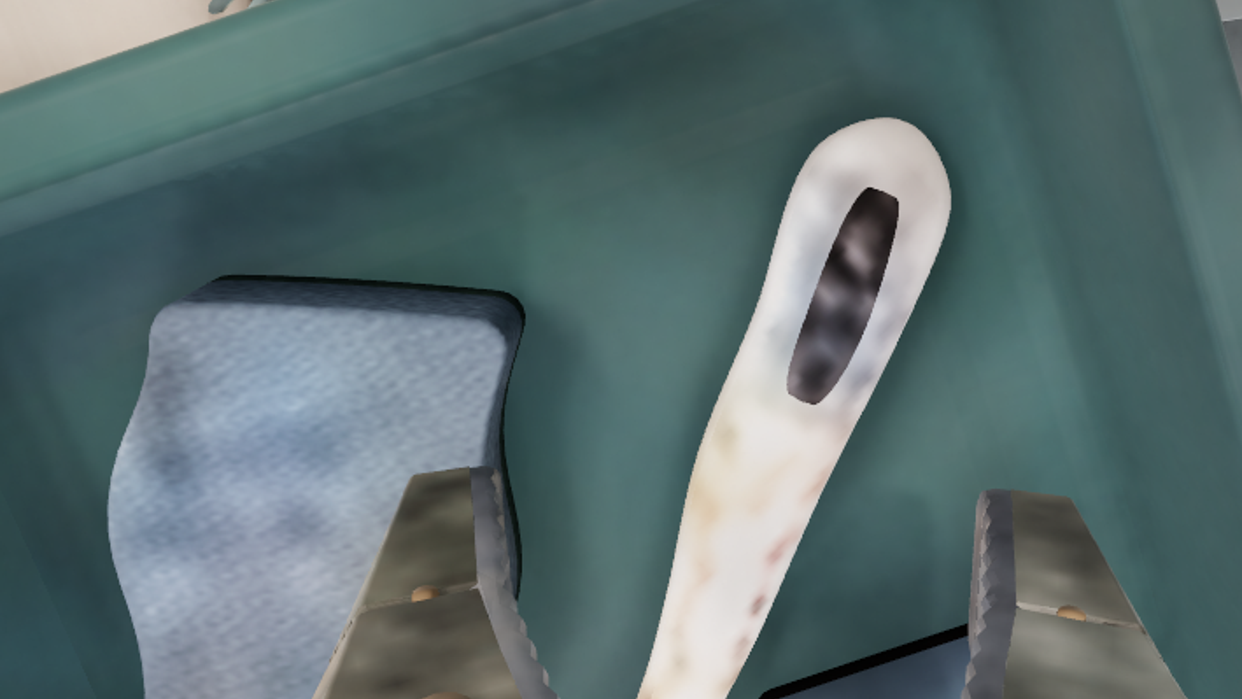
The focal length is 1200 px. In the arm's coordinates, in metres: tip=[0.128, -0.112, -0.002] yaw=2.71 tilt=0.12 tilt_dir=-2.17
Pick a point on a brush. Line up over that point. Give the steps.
Brush: pixel (832, 249)
Going straight down, the gripper lands at: (727, 427)
Gap right in the image ≈ 0.021 m
Gap up in the image ≈ 0.037 m
Image right, in the arm's axes = (cos(yaw), sin(yaw)) = (cos(2.71), sin(2.71)) = (-0.908, 0.418)
Image up, in the arm's axes = (-sin(yaw), cos(yaw)) = (-0.418, -0.908)
Move = gap right · image right + gap up · image up = 0.021 · (-0.908, 0.418) + 0.037 · (-0.418, -0.908) = (-0.035, -0.025) m
New position = tip + move = (0.128, -0.112) + (-0.035, -0.025) = (0.093, -0.137) m
Length of the move = √((-0.035)² + (-0.025)²) = 0.043 m
Lined up before the move (within 0.02 m)? 0.043 ≥ 0.02, so no
